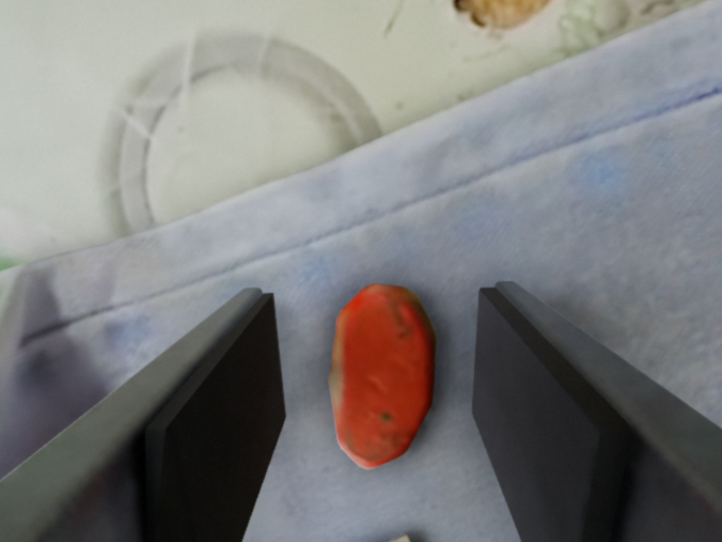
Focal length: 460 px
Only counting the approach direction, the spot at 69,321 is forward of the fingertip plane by 1 centimetre.
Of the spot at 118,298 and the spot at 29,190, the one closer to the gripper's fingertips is the spot at 118,298.
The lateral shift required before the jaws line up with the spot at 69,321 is 7 centimetres left.
